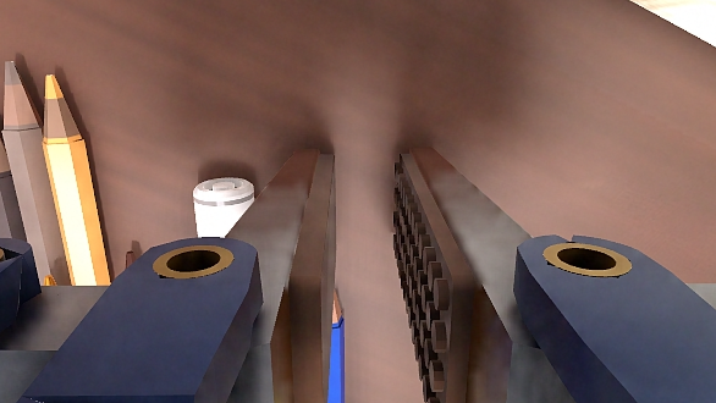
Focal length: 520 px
As the crow flies, the yellow-orange coloured pencil seen at 76,214 to the warm grey coloured pencil seen at 32,167 is 0.011 meters.
The camera sees point 301,153 at a depth of 0.095 meters.
The yellow-orange coloured pencil seen at 76,214 is at a depth of 0.097 meters.
Seen from the camera, the warm grey coloured pencil seen at 32,167 lies at a depth of 0.094 meters.
From the lens, point 22,110 is about 0.092 meters away.
